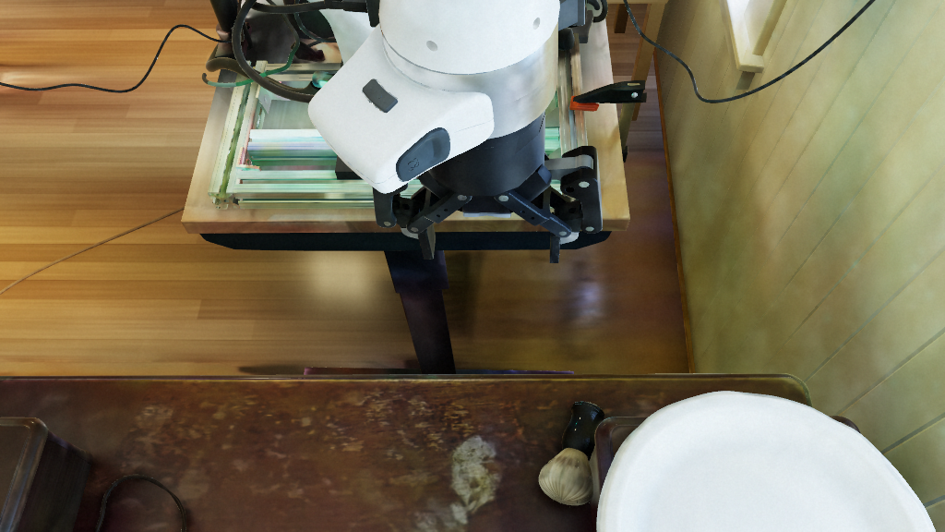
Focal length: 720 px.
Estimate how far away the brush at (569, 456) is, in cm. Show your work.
Actual size ≈ 10.7 cm
Endpoints: (563, 504), (578, 401)
Apparent size = √((578 − 563)² + (504 − 401)²) = 104 px
Depth = focal length × actual size / apparent size = 720 × 10.7 / 104 = 74.1 cm
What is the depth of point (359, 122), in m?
0.348
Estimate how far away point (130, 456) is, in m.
0.784
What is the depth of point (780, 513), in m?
0.599
